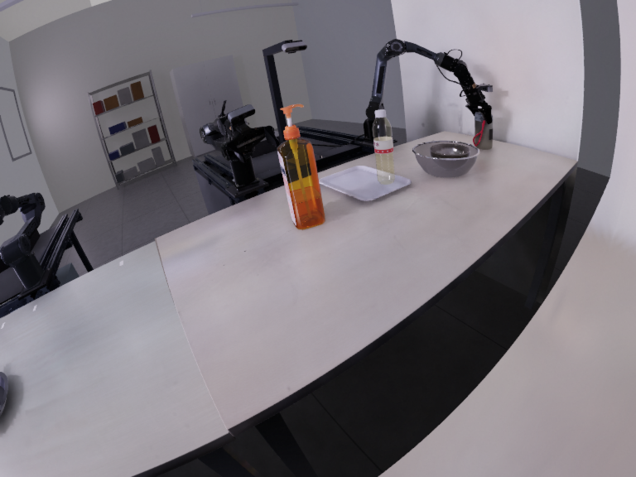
* **spatial distance the water bottle located at column 380, row 143 to the spot at column 416, row 308 (millimetres):** 528
* **the flask located at column 485, row 143 → the spot at column 163, row 461 length (millimetres):** 1354
* **distance the large grey bowl located at column 459, row 169 to the spot at column 277, row 391 (millimetres):** 772
